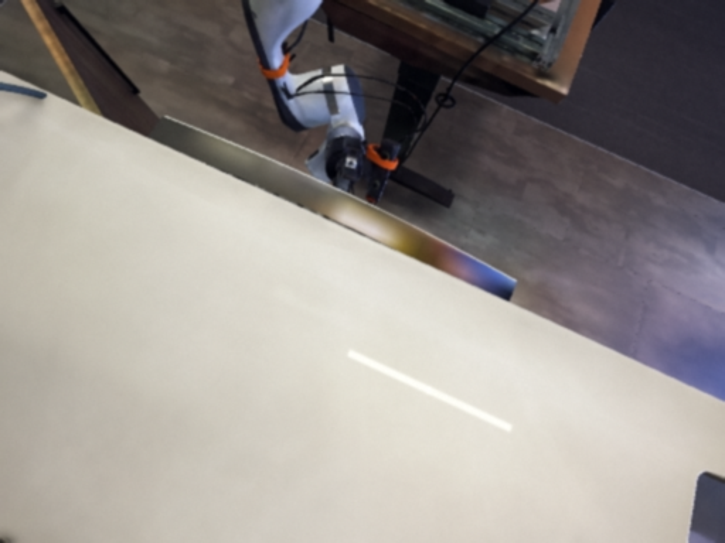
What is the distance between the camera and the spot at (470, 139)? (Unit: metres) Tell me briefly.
Close to 1.37 meters.
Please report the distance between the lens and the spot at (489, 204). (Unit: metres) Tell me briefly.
I'd say 1.31 meters.
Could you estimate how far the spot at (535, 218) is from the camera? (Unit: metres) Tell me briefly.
1.32 meters from the camera.
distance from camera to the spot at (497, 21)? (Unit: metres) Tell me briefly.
Approximately 0.53 meters.
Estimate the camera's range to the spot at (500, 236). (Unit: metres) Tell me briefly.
About 1.29 meters from the camera.
